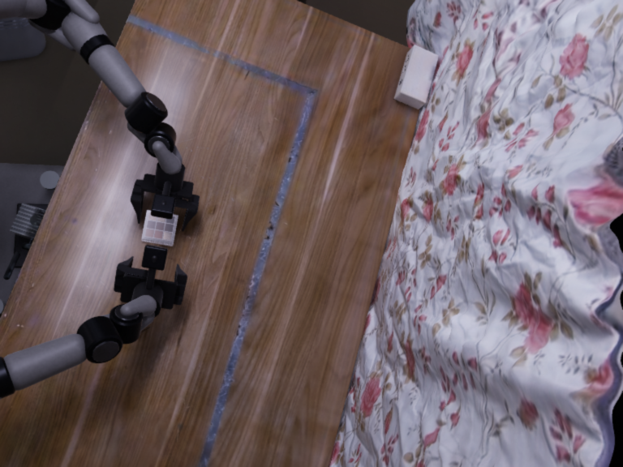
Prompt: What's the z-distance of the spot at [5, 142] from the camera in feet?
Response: 7.2 feet.

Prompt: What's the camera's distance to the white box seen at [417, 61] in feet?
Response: Estimated at 5.2 feet.

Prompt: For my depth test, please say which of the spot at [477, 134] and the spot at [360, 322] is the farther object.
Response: The spot at [360, 322] is deeper.

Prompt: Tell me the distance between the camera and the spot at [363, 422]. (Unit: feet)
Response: The spot at [363, 422] sits about 4.2 feet away.

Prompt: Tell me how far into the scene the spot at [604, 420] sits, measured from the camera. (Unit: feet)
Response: It's 2.0 feet away.

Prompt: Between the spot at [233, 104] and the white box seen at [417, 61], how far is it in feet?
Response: Somewhere around 1.5 feet.

